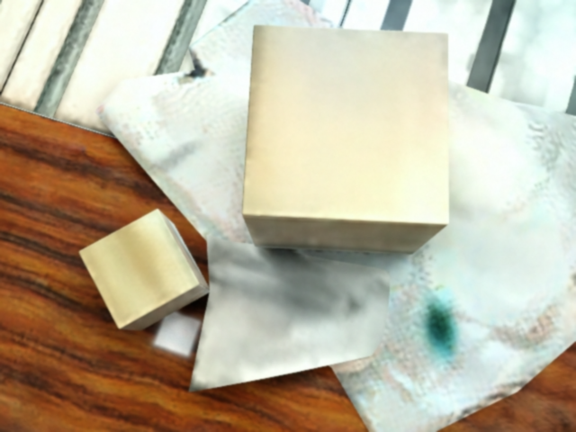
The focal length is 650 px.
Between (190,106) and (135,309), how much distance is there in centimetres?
8.2

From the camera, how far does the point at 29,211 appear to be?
249mm

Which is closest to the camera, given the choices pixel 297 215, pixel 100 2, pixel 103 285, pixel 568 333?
pixel 297 215

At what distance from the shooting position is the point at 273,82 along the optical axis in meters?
0.195

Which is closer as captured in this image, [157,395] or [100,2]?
[157,395]

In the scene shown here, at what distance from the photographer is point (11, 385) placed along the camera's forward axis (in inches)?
9.32

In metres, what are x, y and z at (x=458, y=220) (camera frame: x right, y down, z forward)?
(0.061, 0.002, 0.234)

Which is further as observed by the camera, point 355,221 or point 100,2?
point 100,2

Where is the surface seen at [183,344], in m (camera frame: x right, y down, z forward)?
(-0.039, 0.047, 0.239)

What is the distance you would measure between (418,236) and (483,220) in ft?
0.126

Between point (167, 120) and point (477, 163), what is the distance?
0.115m

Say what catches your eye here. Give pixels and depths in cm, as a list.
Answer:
- large wooden block [328,148]: 19.0 cm
- small wooden block [158,271]: 21.5 cm

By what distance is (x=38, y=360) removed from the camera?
23.8 centimetres

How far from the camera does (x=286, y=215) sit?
18.6cm

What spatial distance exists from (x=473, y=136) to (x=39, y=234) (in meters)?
0.168

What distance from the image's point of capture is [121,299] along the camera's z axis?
0.213 meters

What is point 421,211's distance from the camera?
0.611 feet

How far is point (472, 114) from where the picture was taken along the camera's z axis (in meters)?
0.249
